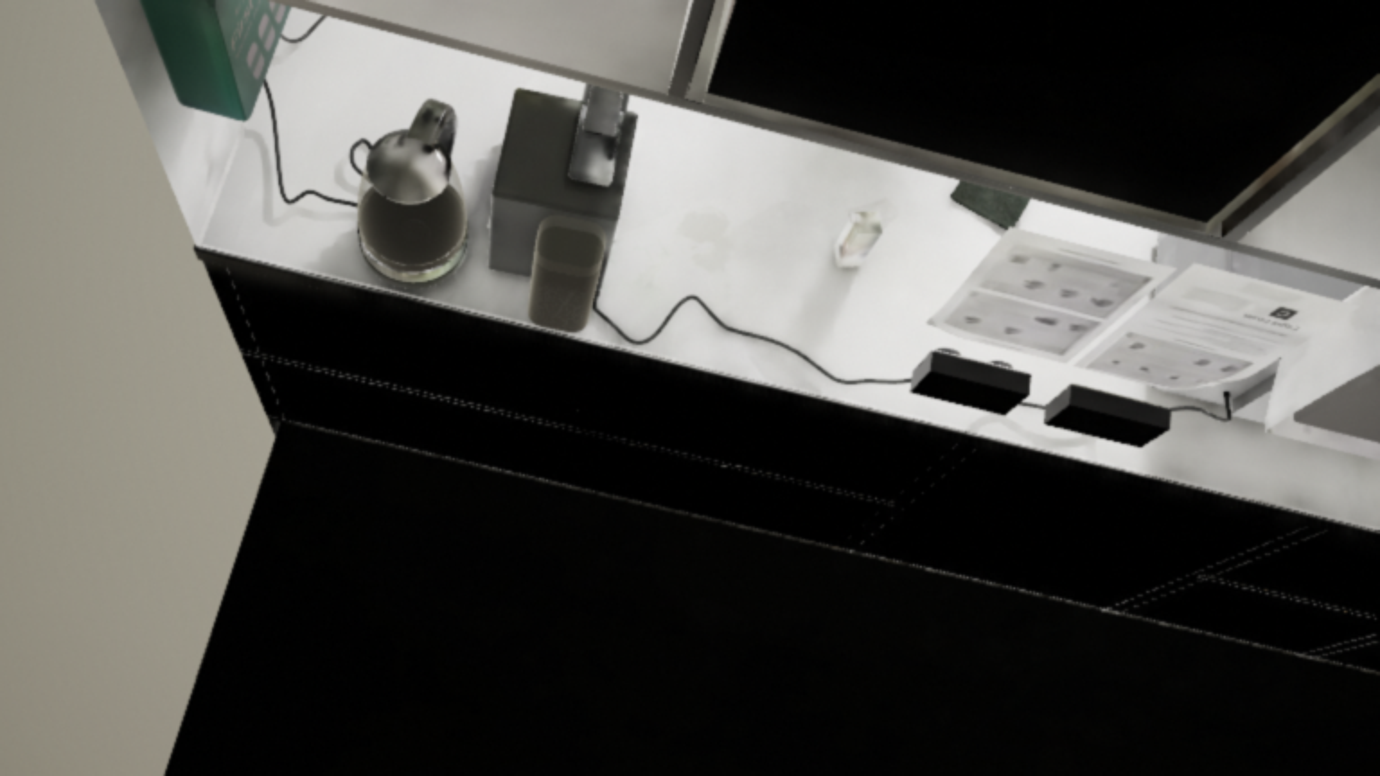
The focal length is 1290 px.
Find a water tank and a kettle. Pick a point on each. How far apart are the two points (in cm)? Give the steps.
Water tank: at (563, 257), depth ≈ 175.3 cm
Kettle: at (403, 216), depth ≈ 176.3 cm
Offset in the image plane ≈ 22.7 cm
Depth offset = 176.3 - 175.3 = 1.0 cm
Straight-line distance = √(offset in the image plane² + depth offset²) = √(22.7² + 1.0²) = 22.7 cm
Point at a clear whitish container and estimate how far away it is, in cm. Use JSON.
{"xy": [865, 232], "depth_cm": 196.6}
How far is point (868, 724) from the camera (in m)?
2.733
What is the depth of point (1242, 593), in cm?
249.5
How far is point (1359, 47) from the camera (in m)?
1.108
